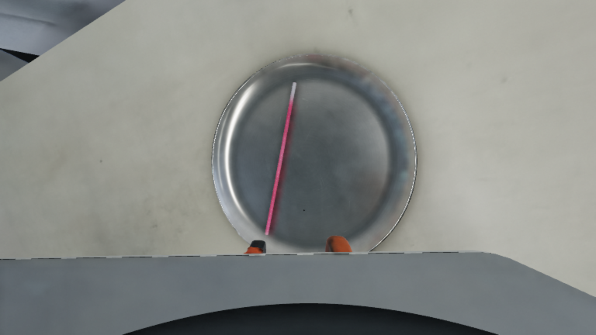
Measured from the camera, the closer of point (81,331) and the pink thin stick at (283,144) is point (81,331).
Measured from the camera, the closer of point (494,43) and point (7,98) is point (494,43).
Measured from the camera, the closer of point (433,283) and point (312,74) is point (433,283).
In this image, the depth of point (372,44) is roughly 0.333 meters.
